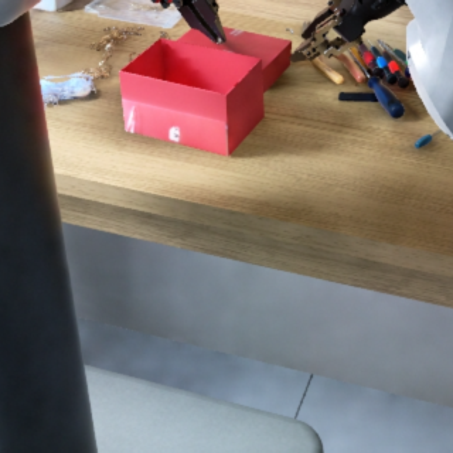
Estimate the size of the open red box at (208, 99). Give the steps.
Physical size ≈ 16.4 cm
Endpoints: (120, 81), (264, 111)
Size in pixels = √((264 - 120)² + (111 - 81)²) = 147 px
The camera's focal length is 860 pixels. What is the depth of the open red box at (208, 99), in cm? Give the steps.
Depth = focal length × physical size / size in pixels = 860 × 16.4 / 147 = 95.9 cm
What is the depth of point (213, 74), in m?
0.98
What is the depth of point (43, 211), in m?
0.75
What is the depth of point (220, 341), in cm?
171.6
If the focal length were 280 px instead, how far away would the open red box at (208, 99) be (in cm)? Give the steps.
Depth = focal length × physical size / size in pixels = 280 × 16.4 / 147 = 31.2 cm
